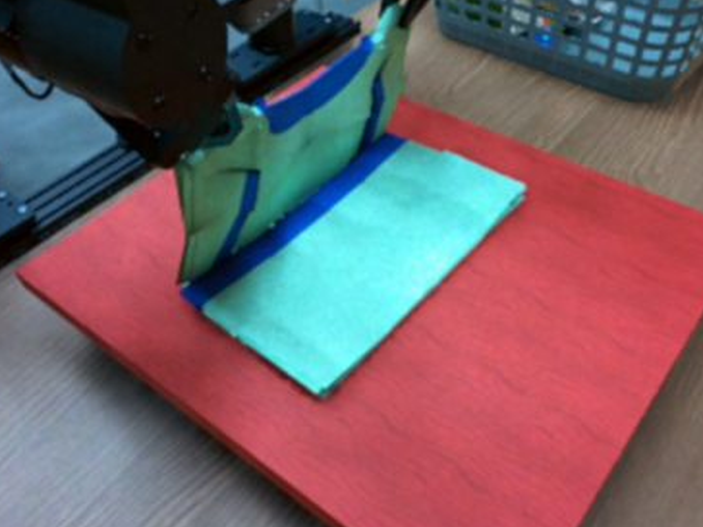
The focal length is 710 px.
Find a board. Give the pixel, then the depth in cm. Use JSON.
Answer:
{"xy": [551, 325], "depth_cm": 54.3}

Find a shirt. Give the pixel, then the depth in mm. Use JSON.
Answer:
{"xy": [290, 277], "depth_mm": 573}

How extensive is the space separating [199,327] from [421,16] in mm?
720

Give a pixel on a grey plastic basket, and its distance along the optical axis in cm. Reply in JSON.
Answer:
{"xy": [665, 29], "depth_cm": 80.3}

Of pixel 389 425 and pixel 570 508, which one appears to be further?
pixel 389 425

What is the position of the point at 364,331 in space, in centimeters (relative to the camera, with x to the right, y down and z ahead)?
(0.9, 5.1, 53.4)

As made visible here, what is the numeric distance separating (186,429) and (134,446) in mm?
44

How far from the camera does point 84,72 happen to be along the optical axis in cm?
26.0

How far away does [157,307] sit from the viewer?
573mm

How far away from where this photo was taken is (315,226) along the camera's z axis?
62.0cm

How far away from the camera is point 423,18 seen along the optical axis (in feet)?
3.548

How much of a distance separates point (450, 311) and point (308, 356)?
12.2 centimetres

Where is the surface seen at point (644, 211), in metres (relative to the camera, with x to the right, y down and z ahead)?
(0.260, -0.046, 0.627)

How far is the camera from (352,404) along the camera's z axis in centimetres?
50.1

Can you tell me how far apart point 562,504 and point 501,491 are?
0.038 metres

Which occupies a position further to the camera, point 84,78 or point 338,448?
point 338,448

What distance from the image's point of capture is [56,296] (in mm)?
587

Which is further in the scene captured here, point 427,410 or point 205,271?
point 205,271

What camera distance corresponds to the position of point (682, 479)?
545mm

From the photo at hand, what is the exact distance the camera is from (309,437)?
485mm
